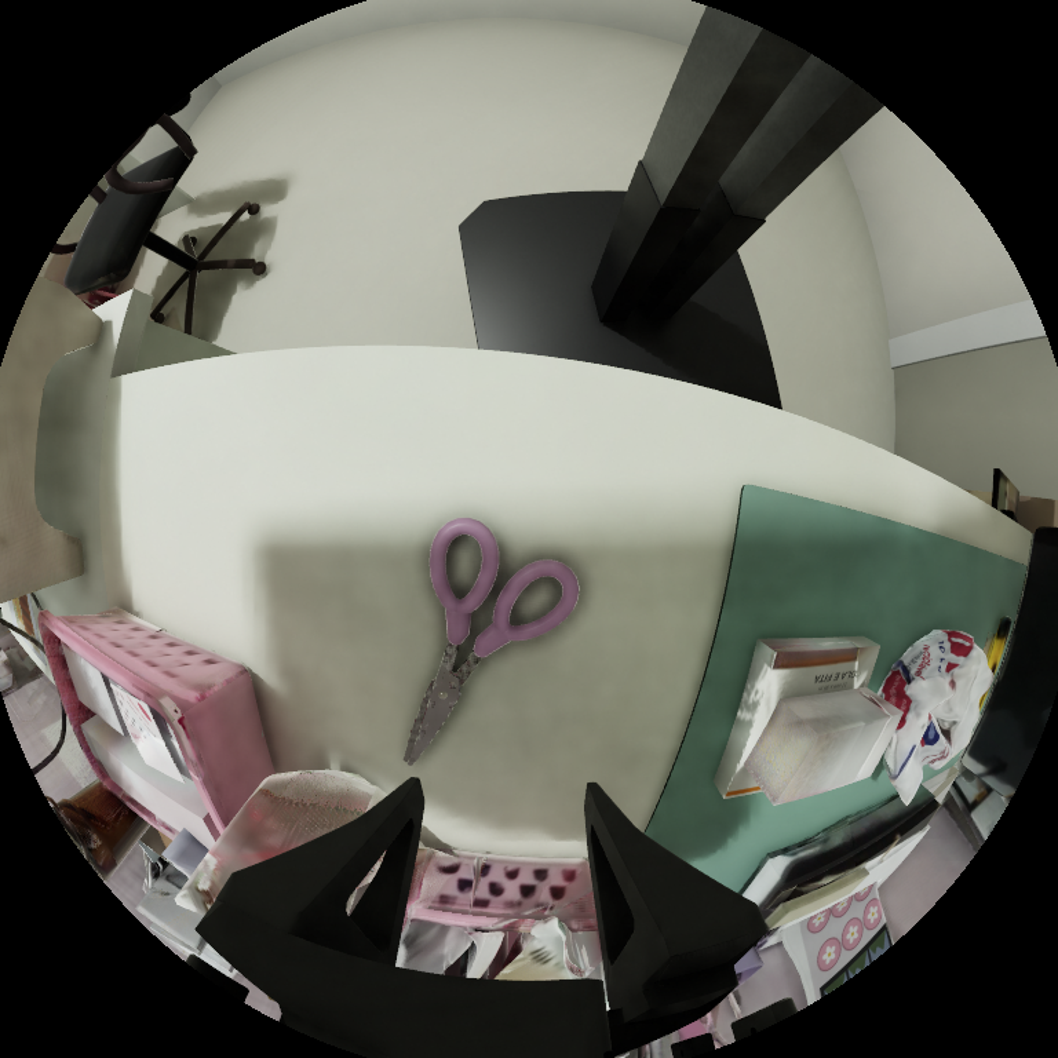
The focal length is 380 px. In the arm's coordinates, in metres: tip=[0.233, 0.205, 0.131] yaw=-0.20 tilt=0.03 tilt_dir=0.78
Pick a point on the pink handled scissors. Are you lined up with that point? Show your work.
Pink handled scissors: at (426, 721)
Spot straight below the gripper: (509, 686)
Offset right in the image ~ -0.044 m
Offset up in the image ~ -0.021 m
Image right, in the arm's axes = (cos(yaw), sin(yaw)) = (cos(-0.20), sin(-0.20)) = (0.980, -0.199)
Image up, in the arm's axes = (-sin(yaw), cos(yaw)) = (0.199, 0.980)
Move = offset right * image right + offset up * image up = -0.044 * (0.980, -0.199) + (-0.021) * (0.199, 0.980) = (-0.047, -0.012) m
New position = tip + move = (0.233, 0.205) + (-0.047, -0.012) = (0.186, 0.193) m
Distance to move = sqrt((-0.047)**2 + (-0.012)**2) = 0.049 m
Lined up (within 0.02 m)? 0.049 >= 0.02, so no
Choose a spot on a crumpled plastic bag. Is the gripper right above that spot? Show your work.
Crumpled plastic bag: at (911, 683)
Spot straight below the gripper: (509, 686)
Offset right in the image ~ 0.295 m
Offset up in the image ~ -0.033 m
Image right, in the arm's axes = (cos(yaw), sin(yaw)) = (cos(-0.20), sin(-0.20)) = (0.980, -0.199)
Image up, in the arm's axes = (-sin(yaw), cos(yaw)) = (0.199, 0.980)
Move = offset right * image right + offset up * image up = 0.295 * (0.980, -0.199) + (-0.033) * (0.199, 0.980) = (0.283, -0.091) m
New position = tip + move = (0.233, 0.205) + (0.283, -0.091) = (0.516, 0.114) m
Distance to move = sqrt(0.283**2 + (-0.091)**2) = 0.297 m
Lined up (within 0.02 m)? 0.297 >= 0.02, so no
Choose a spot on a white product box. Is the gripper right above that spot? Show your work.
White product box: at (766, 678)
Spot straight below the gripper: (509, 686)
Offset right in the image ~ 0.134 m
Offset up in the image ~ 0.005 m
Image right, in the arm's axes = (cos(yaw), sin(yaw)) = (cos(-0.20), sin(-0.20)) = (0.980, -0.199)
Image up, in the arm's axes = (-sin(yaw), cos(yaw)) = (0.199, 0.980)
Move = offset right * image right + offset up * image up = 0.134 * (0.980, -0.199) + 0.005 * (0.199, 0.980) = (0.132, -0.022) m
New position = tip + move = (0.233, 0.205) + (0.132, -0.022) = (0.365, 0.183) m
Distance to move = sqrt(0.132**2 + (-0.022)**2) = 0.134 m
Lined up (within 0.02 m)? 0.134 >= 0.02, so no
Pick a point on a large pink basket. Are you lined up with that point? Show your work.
Large pink basket: at (194, 679)
Spot straight below the gripper: (509, 686)
Offset right in the image ~ -0.166 m
Offset up in the image ~ 0.006 m
Image right, in the arm's axes = (cos(yaw), sin(yaw)) = (cos(-0.20), sin(-0.20)) = (0.980, -0.199)
Image up, in the arm's axes = (-sin(yaw), cos(yaw)) = (0.199, 0.980)
Move = offset right * image right + offset up * image up = -0.166 * (0.980, -0.199) + 0.006 * (0.199, 0.980) = (-0.161, 0.039) m
New position = tip + move = (0.233, 0.205) + (-0.161, 0.039) = (0.072, 0.244) m
Distance to move = sqrt((-0.161)**2 + 0.039**2) = 0.166 m
Lined up (within 0.02 m)? 0.166 >= 0.02, so no
